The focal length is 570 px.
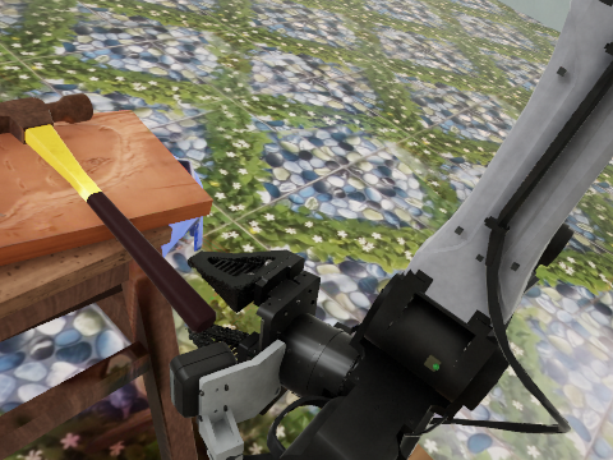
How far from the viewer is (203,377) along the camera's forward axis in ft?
1.171

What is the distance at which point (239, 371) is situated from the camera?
366mm

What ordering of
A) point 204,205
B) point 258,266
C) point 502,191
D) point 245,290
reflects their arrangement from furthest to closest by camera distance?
point 204,205 > point 258,266 > point 245,290 > point 502,191

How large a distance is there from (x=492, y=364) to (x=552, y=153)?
0.444ft

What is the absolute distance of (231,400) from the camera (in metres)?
0.377

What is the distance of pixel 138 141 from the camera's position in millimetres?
603

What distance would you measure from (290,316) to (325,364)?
0.044 m

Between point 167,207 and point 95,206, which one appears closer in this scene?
point 95,206

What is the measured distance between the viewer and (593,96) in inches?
9.64

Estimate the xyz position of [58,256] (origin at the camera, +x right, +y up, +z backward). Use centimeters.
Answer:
(-21.2, -2.2, -48.3)

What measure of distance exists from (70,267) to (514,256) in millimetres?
359

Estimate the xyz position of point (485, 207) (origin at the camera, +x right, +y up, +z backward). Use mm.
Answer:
(93, 12, -291)

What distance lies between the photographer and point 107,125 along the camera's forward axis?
613 mm

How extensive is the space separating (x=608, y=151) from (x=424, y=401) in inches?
7.21

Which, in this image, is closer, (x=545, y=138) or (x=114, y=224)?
(x=545, y=138)

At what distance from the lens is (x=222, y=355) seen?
37.4cm

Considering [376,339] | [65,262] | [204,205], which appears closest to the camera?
[376,339]

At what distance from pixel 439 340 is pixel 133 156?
38.8cm

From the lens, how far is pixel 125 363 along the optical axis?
58.7cm

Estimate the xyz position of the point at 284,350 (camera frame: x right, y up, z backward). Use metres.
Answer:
(-0.016, -0.085, -0.400)

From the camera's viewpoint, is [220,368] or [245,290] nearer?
[220,368]

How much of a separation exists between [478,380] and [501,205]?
0.368 feet

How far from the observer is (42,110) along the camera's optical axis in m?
0.554
